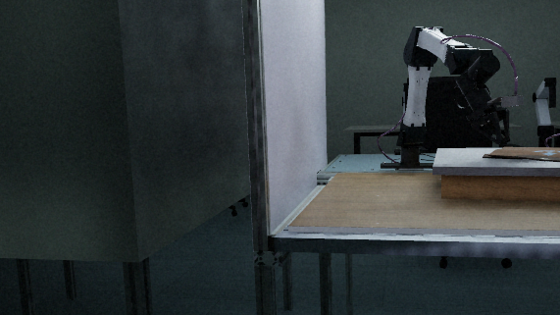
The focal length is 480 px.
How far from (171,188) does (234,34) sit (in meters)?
0.648

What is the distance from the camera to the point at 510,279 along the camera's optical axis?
2.571 metres

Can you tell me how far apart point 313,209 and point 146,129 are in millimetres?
406

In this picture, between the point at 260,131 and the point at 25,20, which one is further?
the point at 25,20

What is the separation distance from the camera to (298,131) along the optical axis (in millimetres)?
1383

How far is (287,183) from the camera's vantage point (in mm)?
1248

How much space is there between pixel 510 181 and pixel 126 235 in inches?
34.08

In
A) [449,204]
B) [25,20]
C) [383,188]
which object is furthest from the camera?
[383,188]

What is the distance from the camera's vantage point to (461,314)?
7.175ft

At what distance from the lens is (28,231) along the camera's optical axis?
1.070 m

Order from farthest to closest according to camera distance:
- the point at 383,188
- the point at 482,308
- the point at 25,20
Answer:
the point at 482,308 → the point at 383,188 → the point at 25,20

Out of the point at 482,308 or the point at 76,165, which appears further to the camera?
the point at 482,308

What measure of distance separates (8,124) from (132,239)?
0.356 m

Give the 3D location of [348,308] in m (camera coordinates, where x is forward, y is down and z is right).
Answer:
(2.246, 0.711, 0.324)

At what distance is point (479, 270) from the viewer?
273.0 centimetres

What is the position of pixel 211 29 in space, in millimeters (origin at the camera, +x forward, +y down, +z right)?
(1396, -362, -193)

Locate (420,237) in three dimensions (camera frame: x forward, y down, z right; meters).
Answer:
(0.888, 0.151, 0.263)

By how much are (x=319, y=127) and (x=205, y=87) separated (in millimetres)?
515

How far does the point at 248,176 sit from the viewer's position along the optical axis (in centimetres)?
170.2

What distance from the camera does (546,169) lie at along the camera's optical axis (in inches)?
41.40

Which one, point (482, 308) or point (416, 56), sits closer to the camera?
point (416, 56)

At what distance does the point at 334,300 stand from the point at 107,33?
185.5 centimetres

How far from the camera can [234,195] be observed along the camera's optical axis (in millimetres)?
1566
